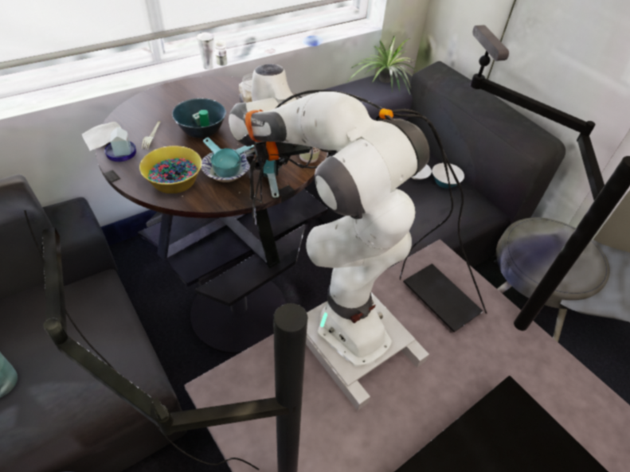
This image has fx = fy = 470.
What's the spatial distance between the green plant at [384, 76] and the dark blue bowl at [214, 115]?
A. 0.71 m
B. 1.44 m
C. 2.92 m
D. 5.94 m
B.
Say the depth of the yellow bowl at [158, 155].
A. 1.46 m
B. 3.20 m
A.
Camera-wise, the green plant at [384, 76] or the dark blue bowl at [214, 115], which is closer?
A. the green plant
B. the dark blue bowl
B.
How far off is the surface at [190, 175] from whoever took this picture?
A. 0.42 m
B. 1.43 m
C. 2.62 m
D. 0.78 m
B.
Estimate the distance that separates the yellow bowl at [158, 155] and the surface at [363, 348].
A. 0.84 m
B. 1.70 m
A.
